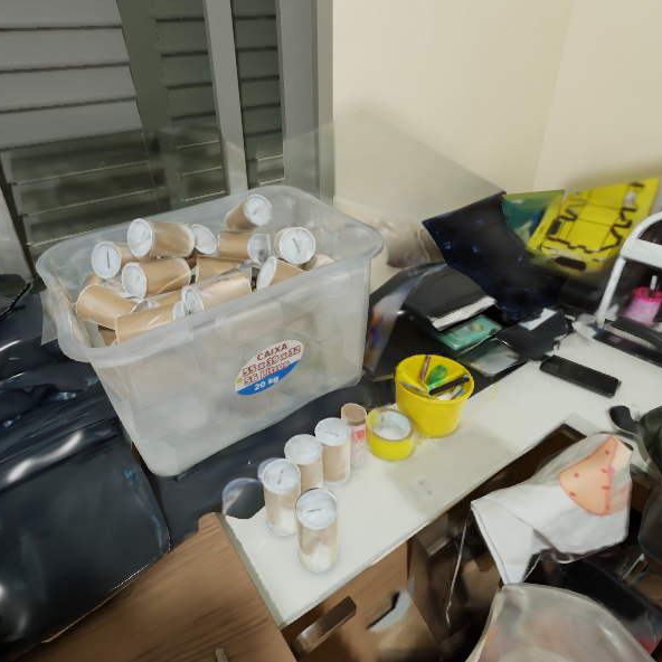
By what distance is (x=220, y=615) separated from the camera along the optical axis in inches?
25.89

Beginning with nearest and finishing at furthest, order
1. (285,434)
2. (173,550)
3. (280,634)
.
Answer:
(280,634) → (173,550) → (285,434)

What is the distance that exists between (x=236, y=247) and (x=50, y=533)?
540 millimetres

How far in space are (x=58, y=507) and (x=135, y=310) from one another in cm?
30.9

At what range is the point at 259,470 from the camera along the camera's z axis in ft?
2.822

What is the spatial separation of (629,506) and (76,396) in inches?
38.36

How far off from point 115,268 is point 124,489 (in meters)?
0.356

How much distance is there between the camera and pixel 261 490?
86.1cm

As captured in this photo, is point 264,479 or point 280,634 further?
point 264,479

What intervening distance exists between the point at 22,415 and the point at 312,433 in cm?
49.2

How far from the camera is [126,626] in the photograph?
25.33 inches

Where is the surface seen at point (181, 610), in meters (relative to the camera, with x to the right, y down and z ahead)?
(-0.207, 0.375, 0.662)

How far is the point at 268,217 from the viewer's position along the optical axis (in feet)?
3.034

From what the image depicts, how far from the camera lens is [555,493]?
847mm

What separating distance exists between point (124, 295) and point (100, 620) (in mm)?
454

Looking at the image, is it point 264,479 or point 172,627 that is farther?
point 264,479

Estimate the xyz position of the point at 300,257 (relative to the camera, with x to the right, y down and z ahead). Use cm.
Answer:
(-5.9, -13.4, 81.9)

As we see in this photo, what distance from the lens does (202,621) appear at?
25.65 inches

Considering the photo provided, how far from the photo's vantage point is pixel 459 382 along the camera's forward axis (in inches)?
39.12

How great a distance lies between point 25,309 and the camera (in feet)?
2.413

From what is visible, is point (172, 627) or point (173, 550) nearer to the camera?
point (172, 627)

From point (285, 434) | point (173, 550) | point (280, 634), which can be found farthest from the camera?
point (285, 434)

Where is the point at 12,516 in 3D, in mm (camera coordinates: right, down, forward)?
(-451, 256, 660)
